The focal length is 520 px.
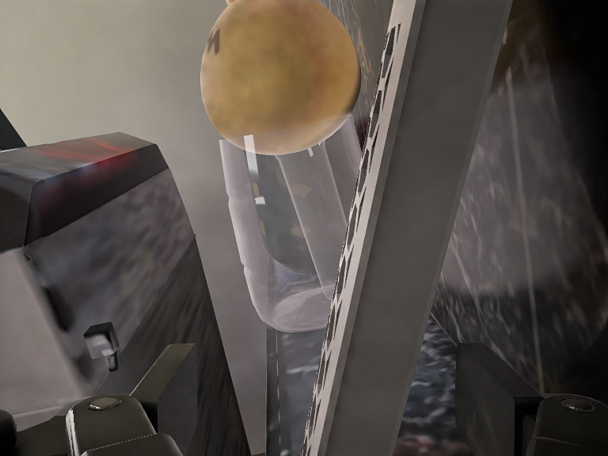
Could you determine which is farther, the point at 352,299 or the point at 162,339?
the point at 162,339

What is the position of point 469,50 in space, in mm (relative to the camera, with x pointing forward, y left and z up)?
(103, -33, 35)

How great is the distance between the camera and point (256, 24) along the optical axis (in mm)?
355

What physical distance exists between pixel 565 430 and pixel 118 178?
662 mm

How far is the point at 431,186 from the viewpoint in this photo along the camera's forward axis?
0.111m

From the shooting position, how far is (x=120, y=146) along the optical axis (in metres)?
0.764

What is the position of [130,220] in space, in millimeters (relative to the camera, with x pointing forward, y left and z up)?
(666, 223, 10)

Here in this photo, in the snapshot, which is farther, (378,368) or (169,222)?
(169,222)

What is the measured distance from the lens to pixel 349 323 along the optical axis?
0.121 meters

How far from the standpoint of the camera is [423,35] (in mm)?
104

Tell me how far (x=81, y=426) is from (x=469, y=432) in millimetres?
85

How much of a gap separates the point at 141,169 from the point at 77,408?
73.8cm

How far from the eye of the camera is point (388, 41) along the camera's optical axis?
5.06 inches

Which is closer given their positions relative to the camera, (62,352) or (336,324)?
(336,324)

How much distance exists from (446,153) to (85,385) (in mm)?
423

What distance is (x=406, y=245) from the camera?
0.115m

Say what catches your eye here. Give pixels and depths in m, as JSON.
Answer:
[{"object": "slatted rectangular box", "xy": [448, 96], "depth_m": 0.106}, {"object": "yellow-topped clear bottle", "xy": [305, 73], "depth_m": 0.351}]

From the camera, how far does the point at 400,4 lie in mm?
118
